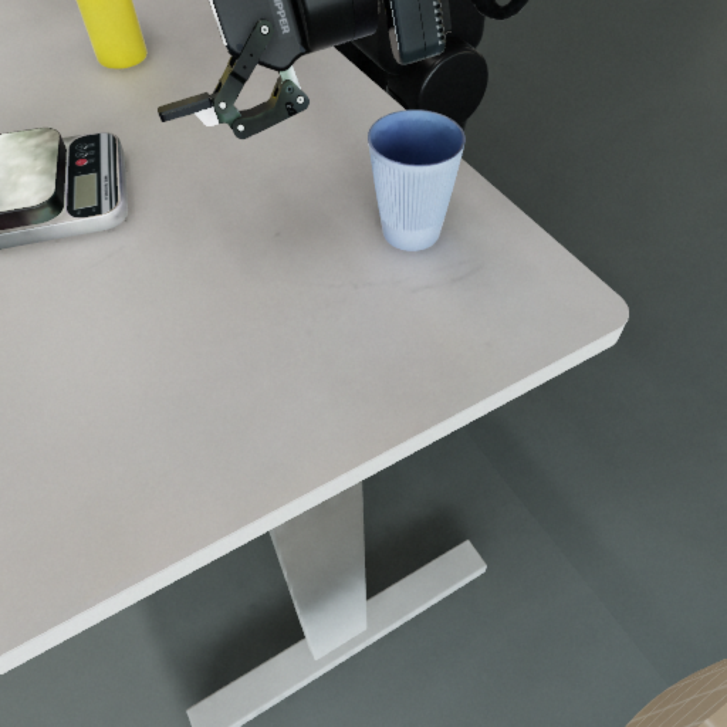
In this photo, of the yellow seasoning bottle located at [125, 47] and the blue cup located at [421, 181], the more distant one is the yellow seasoning bottle.
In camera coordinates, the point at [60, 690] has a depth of 104.4 cm.
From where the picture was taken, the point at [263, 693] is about 100.0 cm away.
